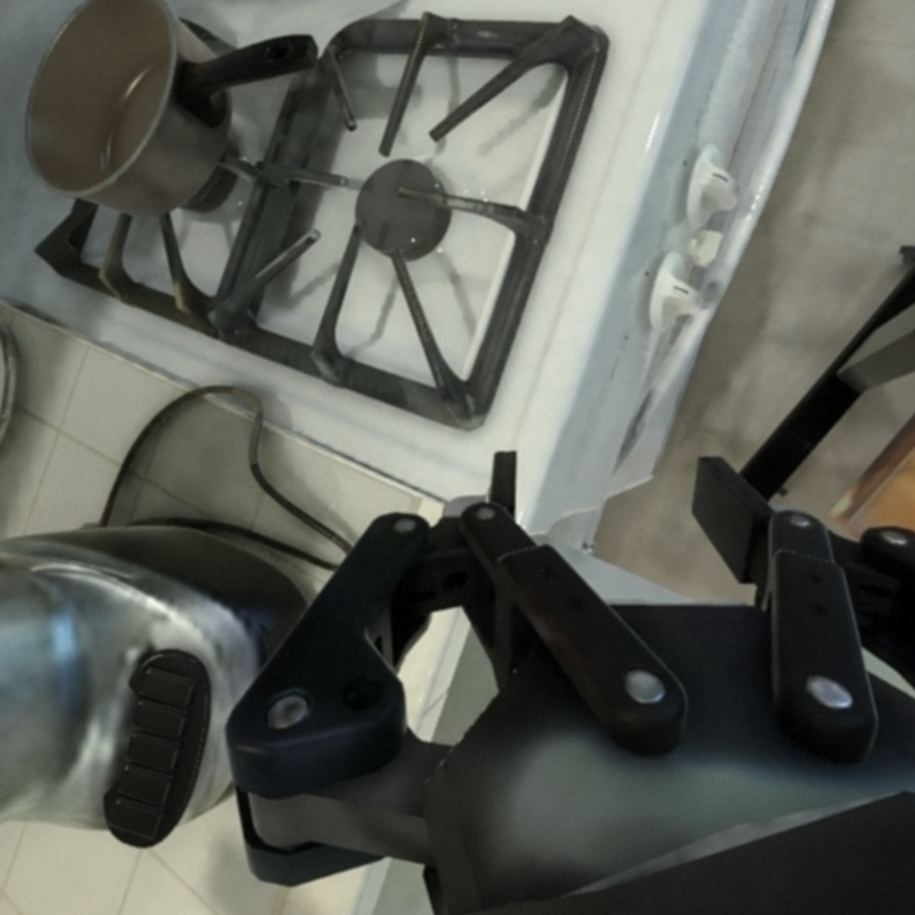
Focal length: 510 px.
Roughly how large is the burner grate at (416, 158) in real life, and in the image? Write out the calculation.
Real span ≈ 26.4 cm
Edge pixels: (337, 387), (466, 19)
Apparent span = sqrt((466 - 337)^2 + (387 - 19)^2) = 390 px
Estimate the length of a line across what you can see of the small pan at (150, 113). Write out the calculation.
Real span ≈ 13.8 cm
Edge pixels: (131, 215), (188, 28)
Apparent span = sqrt((188 - 131)^2 + (215 - 28)^2) = 195 px
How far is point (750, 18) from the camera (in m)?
0.355
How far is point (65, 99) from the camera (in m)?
0.400
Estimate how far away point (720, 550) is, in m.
0.146
